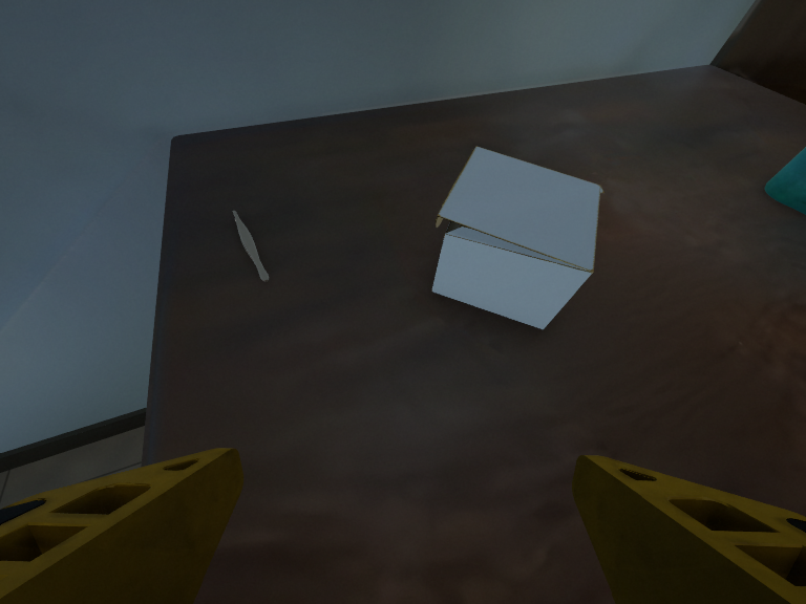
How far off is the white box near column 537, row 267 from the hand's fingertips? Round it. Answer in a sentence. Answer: It's 0.15 metres.
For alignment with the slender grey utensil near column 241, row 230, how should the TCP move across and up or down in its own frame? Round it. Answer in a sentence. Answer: The gripper should go 0.15 metres left and 0.05 metres up.
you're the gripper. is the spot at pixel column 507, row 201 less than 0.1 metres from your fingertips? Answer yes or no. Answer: no
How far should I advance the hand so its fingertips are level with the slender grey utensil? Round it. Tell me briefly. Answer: 0.20 metres more.
